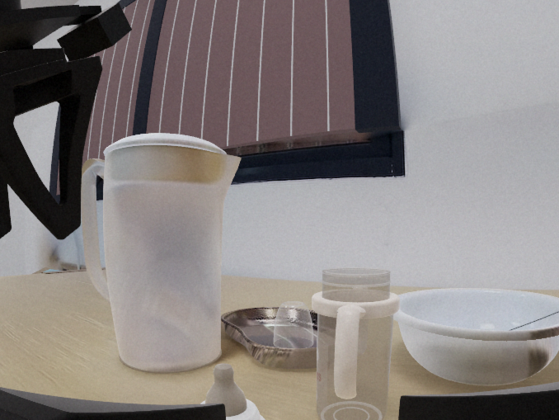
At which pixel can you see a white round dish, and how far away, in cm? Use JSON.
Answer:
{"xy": [453, 337], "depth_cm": 21.0}

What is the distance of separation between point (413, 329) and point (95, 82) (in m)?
0.278

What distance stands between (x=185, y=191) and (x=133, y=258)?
0.074 meters

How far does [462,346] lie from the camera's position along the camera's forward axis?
0.215m

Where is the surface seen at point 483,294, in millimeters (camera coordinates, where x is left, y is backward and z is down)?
(-244, -351, 99)

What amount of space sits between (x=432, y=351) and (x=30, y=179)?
284 mm

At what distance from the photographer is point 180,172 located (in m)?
0.288

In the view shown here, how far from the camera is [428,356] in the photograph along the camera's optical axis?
0.801 ft

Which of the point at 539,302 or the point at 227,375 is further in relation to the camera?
the point at 539,302

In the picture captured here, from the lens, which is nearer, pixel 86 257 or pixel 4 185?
pixel 4 185

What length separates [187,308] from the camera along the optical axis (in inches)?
11.32

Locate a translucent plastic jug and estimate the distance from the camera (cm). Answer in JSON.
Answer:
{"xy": [165, 268], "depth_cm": 27.9}

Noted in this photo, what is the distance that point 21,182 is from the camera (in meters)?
0.109

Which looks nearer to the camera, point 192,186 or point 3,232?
point 3,232

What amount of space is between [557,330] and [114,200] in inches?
14.90

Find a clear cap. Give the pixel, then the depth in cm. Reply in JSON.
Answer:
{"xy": [291, 324], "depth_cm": 35.1}

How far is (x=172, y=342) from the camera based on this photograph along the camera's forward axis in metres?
0.278

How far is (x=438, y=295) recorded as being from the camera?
14.32 inches

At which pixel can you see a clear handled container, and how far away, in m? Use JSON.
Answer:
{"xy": [351, 343], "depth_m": 0.156}

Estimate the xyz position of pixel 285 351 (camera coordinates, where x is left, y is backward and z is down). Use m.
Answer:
(-0.004, -0.290, 0.127)

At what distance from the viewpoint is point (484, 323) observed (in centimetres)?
33.6
